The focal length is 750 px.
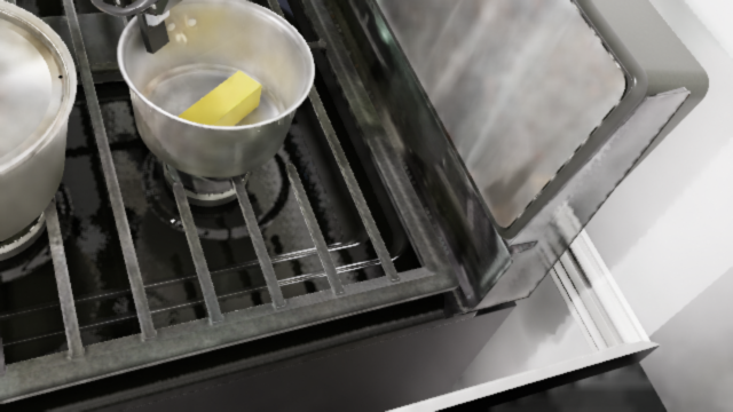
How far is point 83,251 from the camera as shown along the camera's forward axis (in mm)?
655

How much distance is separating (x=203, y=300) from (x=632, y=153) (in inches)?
14.11

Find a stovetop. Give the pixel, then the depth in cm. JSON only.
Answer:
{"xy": [402, 288], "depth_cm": 63.0}

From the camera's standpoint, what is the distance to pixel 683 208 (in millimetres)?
602

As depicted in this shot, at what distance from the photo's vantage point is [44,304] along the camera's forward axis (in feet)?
2.029

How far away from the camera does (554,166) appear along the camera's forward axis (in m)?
0.524

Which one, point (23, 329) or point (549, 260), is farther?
point (549, 260)

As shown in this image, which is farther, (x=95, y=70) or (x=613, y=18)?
(x=95, y=70)

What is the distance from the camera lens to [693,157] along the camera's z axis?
1.914 feet

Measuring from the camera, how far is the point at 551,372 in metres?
0.618

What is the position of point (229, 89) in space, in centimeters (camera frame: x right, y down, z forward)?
(-11.9, -10.1, 65.0)

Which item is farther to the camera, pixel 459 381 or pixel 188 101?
pixel 459 381

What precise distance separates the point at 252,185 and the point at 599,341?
362 mm

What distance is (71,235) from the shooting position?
0.661 meters

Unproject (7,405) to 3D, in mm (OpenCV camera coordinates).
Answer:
(-259, 144, 541)

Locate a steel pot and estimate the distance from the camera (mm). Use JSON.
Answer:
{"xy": [26, 193], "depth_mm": 536}

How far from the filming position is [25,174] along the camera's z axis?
0.515m

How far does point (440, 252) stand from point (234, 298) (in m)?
0.182

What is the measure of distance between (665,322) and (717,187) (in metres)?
0.136
